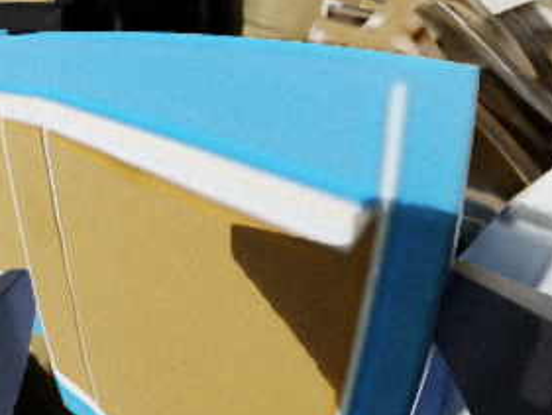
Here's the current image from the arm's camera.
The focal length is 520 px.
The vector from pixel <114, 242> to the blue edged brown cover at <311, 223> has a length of 10cm.
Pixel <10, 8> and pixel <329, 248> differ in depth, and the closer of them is pixel <329, 248>.
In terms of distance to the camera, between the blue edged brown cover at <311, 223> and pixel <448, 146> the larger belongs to the blue edged brown cover at <311, 223>.
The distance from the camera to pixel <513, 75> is 13cm.
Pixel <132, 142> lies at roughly 16cm from the camera.
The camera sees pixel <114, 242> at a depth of 19cm.
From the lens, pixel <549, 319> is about 8cm away.
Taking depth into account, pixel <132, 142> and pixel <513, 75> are 12cm apart.
